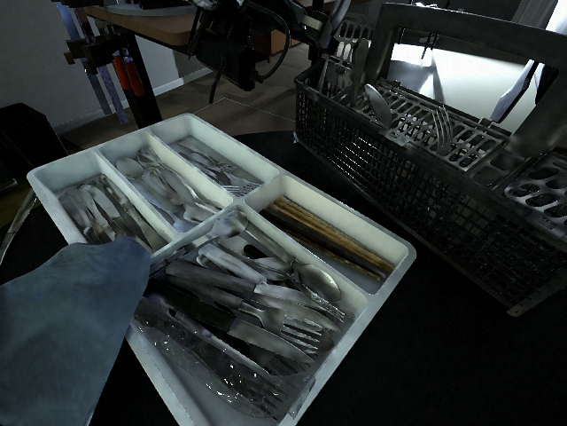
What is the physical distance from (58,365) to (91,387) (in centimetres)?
3.6

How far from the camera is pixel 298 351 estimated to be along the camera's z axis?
250mm

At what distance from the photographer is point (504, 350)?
0.936ft

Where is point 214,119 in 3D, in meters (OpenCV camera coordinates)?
(-0.546, -0.744, 2.117)

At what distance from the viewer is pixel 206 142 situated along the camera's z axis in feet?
1.768

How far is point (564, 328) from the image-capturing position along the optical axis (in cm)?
30.2

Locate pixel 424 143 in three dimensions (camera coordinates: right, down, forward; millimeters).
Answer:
(204, -100, 383)

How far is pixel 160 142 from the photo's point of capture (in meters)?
0.471

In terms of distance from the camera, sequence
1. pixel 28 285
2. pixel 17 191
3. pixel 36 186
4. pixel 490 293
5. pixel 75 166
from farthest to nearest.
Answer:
pixel 17 191 → pixel 75 166 → pixel 36 186 → pixel 490 293 → pixel 28 285

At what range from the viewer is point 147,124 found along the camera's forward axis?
90.8 cm

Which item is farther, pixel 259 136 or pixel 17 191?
pixel 17 191

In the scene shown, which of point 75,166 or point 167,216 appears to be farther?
point 75,166

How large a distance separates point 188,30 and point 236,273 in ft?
1.414

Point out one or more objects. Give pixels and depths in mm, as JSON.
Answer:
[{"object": "wrapped fork", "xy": [213, 372], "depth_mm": 228}, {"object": "grey dishwasher cutlery basket", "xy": [549, 122], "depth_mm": 263}, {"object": "grey fork", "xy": [270, 320], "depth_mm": 274}, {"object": "grey knife", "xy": [287, 292], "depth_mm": 299}, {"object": "spoon", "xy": [137, 172], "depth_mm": 475}]

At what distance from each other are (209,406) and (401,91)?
441mm

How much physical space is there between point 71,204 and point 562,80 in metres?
0.616

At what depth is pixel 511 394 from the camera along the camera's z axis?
0.258 meters

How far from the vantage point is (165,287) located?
29.2 cm
